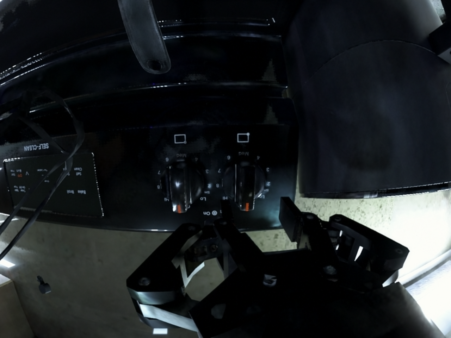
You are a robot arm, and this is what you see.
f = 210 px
Up/down (gripper camera) from the gripper axis to pixel <294, 156> - up
Up/down (gripper camera) from the gripper axis to pixel <136, 216> - down
Up/down (gripper camera) from the gripper axis to pixel <104, 46> - up
pixel <104, 46> horizontal side vs hand - left
pixel <136, 216> side relative to gripper (left/right) - left
pixel <294, 156> along-axis offset from fingertips - 3.2 inches
L/R of pixel <294, 156> w.r.t. gripper - right
